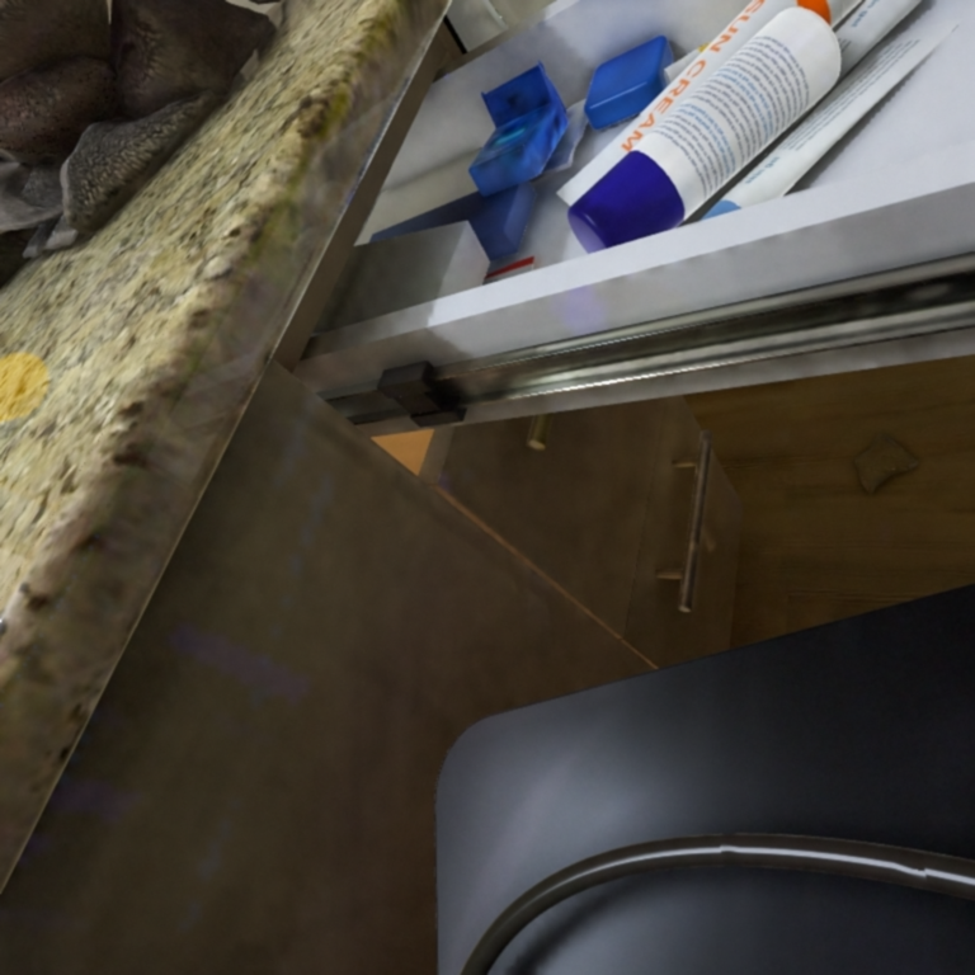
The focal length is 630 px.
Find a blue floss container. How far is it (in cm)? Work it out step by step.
Position in the image: (530, 136)
Edge pixels: (481, 149), (563, 103)
Apparent size = √((563 - 481)² + (149 - 103)²) = 94 px
True size ≈ 5.3 cm
Depth = focal length × true size / apparent size = 630 × 5.3 / 94 = 35.5 cm
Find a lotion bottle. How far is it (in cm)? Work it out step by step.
Position in the image: (731, 133)
Edge pixels: (678, 106), (737, 171)
Apparent size = √((737 - 678)² + (171 - 106)²) = 88 px
True size ≈ 3.6 cm
Depth = focal length × true size / apparent size = 630 × 3.6 / 88 = 25.8 cm
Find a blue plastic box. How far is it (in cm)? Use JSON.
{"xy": [622, 92], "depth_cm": 33.8}
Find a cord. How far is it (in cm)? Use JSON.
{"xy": [851, 860], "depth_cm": 11.2}
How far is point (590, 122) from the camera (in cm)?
35.7
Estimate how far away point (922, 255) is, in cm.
17.6
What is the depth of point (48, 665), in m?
0.170
